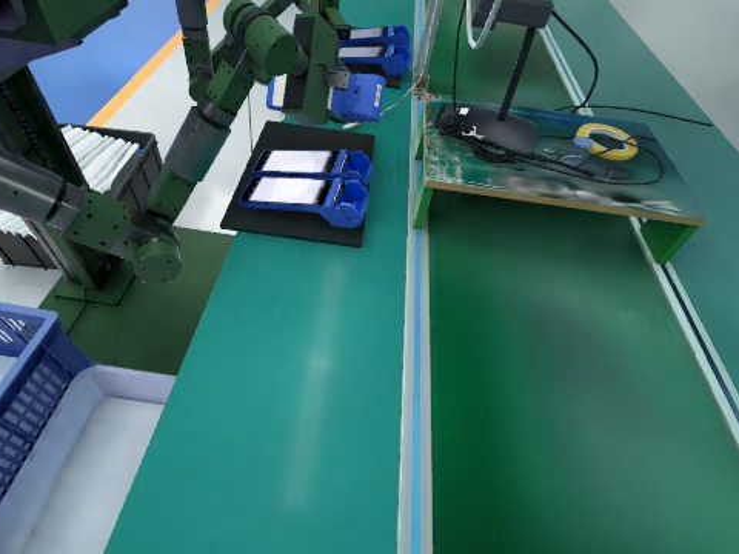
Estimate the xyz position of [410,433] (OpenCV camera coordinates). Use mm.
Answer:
(50, 198, 517)

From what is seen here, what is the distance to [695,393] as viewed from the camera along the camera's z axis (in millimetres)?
620

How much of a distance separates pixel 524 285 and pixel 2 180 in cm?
74.2

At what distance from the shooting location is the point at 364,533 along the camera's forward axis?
44.2cm

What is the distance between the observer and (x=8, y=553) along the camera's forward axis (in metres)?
0.605

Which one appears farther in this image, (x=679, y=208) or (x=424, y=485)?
(x=679, y=208)

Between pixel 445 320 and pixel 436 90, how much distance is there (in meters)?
0.761

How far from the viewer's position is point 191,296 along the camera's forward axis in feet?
3.790

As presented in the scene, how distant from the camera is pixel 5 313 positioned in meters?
0.697

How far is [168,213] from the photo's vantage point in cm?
60.4

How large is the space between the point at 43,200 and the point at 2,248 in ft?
4.220

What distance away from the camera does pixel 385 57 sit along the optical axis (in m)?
1.077

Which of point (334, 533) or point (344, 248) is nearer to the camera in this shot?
point (334, 533)

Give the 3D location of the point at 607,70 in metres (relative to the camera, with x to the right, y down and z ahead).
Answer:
(0.747, -0.656, 1.329)

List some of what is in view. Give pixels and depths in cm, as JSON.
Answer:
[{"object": "low raised platform", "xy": [658, 202], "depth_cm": 71.4}, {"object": "black barcode scanner", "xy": [487, 123], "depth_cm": 76.6}, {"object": "yellow tape roll", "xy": [590, 128], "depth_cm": 82.9}, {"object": "blue payment terminal", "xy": [341, 163], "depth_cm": 75.5}]

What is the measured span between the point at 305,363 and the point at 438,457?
0.684 ft

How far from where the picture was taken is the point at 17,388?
63.6 cm

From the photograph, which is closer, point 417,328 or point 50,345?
point 417,328
